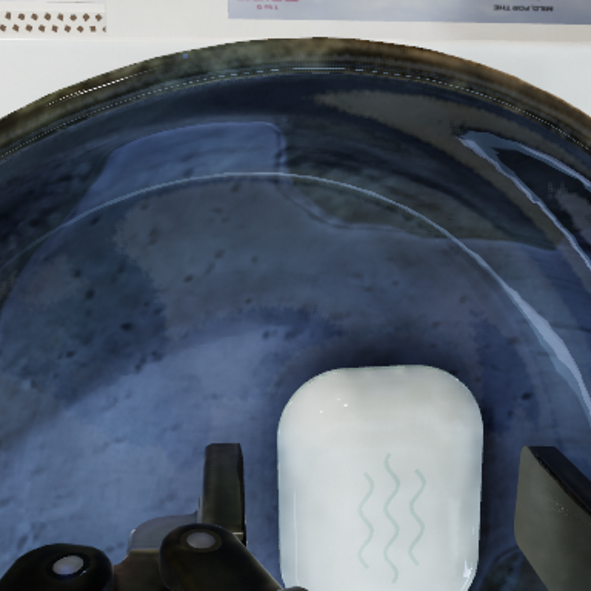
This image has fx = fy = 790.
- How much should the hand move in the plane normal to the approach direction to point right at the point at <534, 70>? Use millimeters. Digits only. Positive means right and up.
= (+42, +86)
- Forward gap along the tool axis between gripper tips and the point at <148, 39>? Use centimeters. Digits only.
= 2.1
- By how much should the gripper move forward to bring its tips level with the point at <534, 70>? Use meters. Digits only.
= 0.037
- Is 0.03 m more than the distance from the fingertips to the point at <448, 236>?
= No
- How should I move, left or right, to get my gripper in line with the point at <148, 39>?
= left
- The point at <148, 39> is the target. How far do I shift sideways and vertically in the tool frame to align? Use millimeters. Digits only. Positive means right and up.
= (-48, +91)
